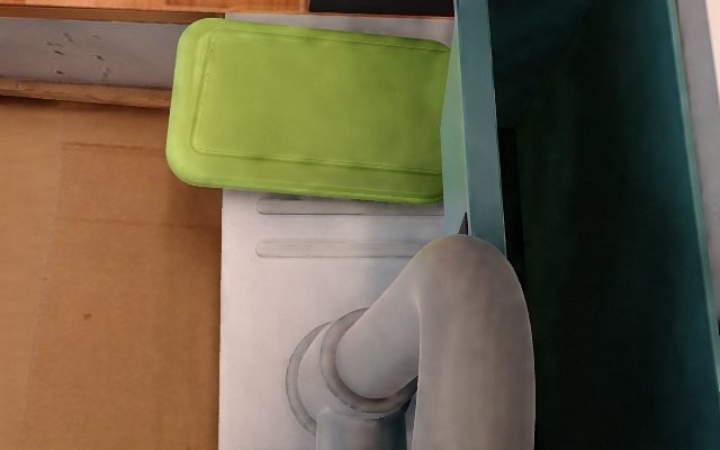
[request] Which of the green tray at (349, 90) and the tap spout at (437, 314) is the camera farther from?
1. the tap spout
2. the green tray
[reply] 2.
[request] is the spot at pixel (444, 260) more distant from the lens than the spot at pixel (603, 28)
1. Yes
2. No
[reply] 2.
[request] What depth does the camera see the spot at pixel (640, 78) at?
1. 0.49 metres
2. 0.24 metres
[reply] 2.
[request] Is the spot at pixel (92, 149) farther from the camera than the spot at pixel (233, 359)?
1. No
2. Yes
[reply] 2.
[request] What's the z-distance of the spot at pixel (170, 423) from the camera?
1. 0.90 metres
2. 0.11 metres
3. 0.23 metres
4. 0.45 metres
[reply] 4.
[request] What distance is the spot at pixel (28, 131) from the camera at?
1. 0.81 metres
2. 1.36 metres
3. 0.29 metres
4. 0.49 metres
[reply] 4.
